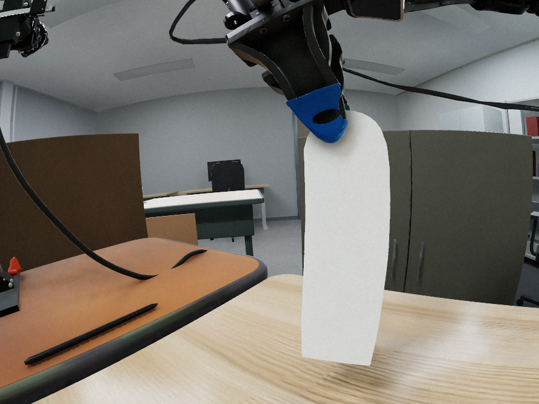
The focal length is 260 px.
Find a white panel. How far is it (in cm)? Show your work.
Position in the image: (331, 175)
Endpoints: (304, 237), (389, 238)
Size in the image = √((389 - 304)² + (238 - 237)²) = 85 px
True size ≈ 4.7 cm
Distance from the camera = focal length × true size / size in the image = 260 × 4.7 / 85 = 14.4 cm
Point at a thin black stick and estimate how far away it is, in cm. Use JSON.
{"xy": [76, 342], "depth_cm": 18.6}
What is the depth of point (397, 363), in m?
0.176
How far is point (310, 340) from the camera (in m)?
0.148
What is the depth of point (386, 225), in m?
0.127
